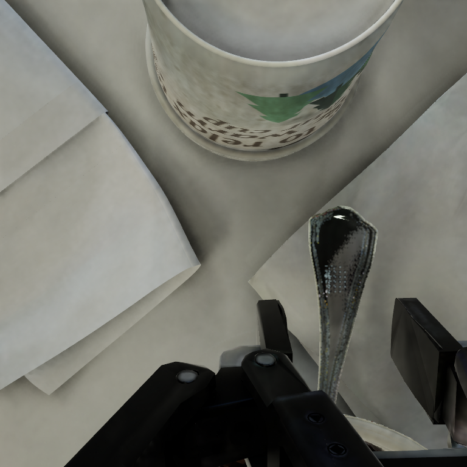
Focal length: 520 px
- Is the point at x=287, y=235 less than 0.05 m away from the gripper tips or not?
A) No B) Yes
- A) No
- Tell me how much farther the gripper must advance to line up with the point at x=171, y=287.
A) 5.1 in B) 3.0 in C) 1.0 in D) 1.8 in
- B) 3.0 in
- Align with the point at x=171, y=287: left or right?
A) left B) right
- A) left
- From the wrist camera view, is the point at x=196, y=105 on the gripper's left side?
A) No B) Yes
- B) Yes
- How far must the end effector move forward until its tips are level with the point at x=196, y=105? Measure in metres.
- 0.013 m
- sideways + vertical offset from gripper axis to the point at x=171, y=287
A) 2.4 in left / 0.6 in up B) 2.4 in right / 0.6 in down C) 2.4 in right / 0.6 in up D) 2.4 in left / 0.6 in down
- D) 2.4 in left / 0.6 in down
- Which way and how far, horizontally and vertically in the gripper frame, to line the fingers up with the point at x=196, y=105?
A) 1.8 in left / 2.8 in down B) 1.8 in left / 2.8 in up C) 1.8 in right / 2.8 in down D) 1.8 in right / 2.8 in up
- B) 1.8 in left / 2.8 in up
